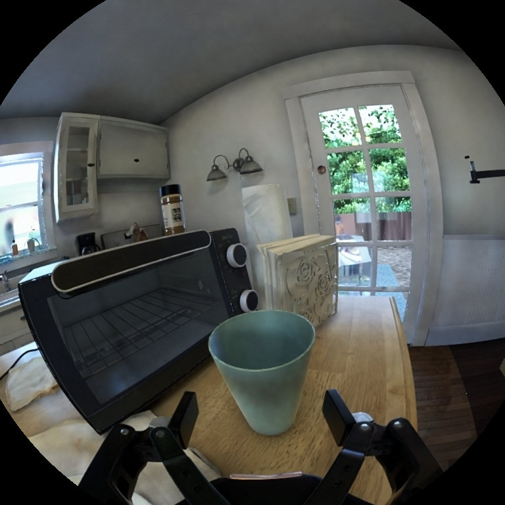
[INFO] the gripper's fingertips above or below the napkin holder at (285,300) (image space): below
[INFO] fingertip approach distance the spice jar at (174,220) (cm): 24.7
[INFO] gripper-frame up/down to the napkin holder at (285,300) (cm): 2.7 up
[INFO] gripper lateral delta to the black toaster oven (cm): 12.1 to the left
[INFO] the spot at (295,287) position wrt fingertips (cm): 6.3 to the right; 4.5 up; 19.4 forward
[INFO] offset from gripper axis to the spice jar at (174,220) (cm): 15.6 to the left; 16.3 up
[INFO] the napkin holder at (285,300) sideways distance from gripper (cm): 4.4 to the right
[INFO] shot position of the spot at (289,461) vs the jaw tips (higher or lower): lower
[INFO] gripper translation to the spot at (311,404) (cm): 6.7 to the right; 8.5 down; 7.2 forward
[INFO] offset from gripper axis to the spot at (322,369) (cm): 9.7 to the right; 7.0 down
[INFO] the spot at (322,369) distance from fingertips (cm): 17.7
